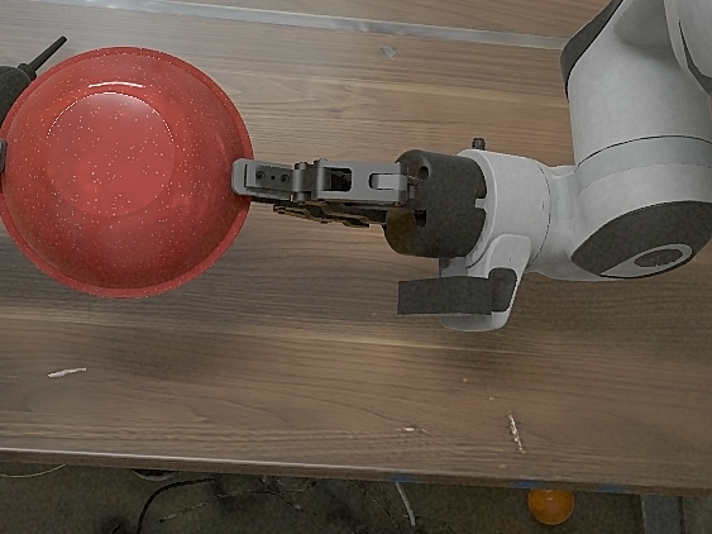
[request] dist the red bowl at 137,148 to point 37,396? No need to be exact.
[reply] 0.26 metres
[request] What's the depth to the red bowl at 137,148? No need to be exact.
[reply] 0.55 metres
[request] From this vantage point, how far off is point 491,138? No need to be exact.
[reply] 0.89 metres
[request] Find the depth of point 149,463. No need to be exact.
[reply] 0.71 metres
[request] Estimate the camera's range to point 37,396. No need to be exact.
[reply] 0.72 metres
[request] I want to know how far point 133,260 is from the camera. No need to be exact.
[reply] 0.56 metres
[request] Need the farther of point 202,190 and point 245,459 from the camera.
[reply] point 245,459
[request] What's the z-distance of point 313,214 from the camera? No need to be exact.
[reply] 0.63 metres
